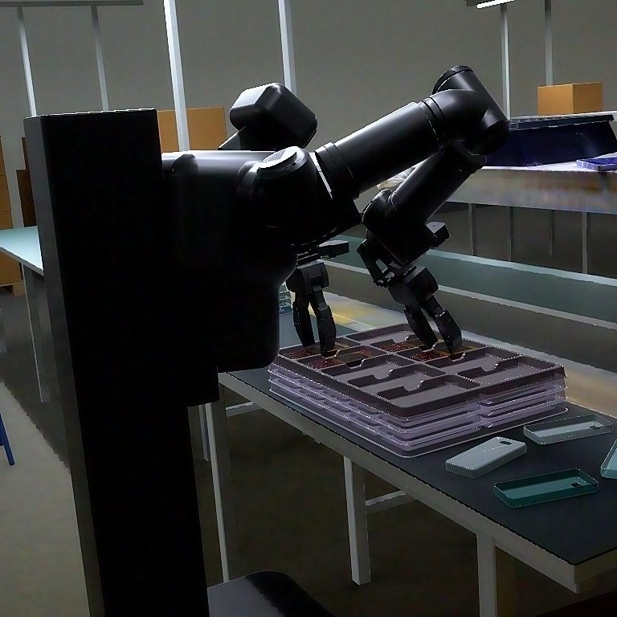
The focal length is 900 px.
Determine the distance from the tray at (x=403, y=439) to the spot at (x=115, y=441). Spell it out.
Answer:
Forty-six centimetres
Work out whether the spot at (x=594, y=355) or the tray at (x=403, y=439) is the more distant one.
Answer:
The spot at (x=594, y=355)
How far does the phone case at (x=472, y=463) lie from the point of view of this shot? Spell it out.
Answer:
One hundred thirty-six centimetres
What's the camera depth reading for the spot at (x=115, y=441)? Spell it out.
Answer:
One hundred forty-three centimetres
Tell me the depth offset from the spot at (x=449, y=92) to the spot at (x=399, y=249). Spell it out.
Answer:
Twenty-one centimetres
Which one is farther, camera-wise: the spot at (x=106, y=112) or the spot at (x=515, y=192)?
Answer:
The spot at (x=515, y=192)
